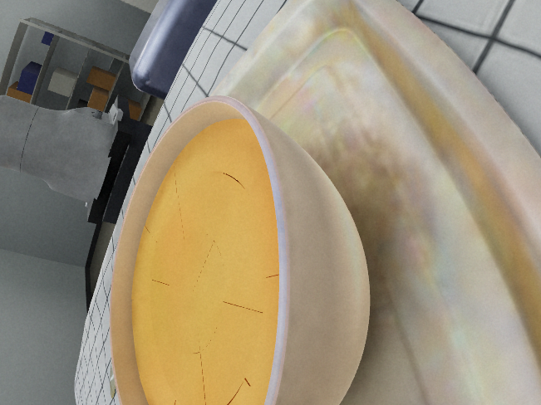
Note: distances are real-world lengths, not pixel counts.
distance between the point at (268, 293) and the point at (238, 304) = 12 mm.
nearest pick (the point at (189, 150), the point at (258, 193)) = The point at (258, 193).
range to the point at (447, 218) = 85 mm.
